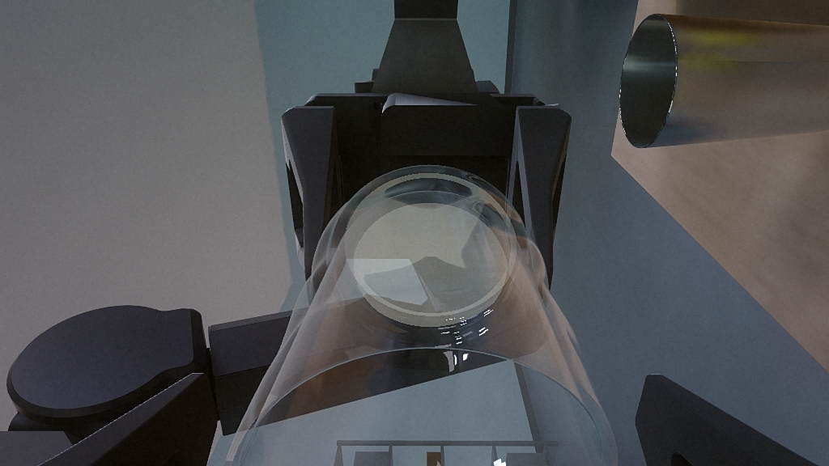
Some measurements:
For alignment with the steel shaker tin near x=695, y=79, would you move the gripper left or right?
right
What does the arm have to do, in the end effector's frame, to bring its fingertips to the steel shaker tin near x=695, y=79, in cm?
right by 15.3, up by 2.7, forward by 21.3
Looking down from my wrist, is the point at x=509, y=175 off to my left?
Nope
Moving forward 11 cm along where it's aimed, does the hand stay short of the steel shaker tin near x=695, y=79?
Yep
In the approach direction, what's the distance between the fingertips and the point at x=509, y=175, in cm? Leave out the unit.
11.4
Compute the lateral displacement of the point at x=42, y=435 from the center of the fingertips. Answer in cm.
left by 24.9
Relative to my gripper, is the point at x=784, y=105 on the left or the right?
right
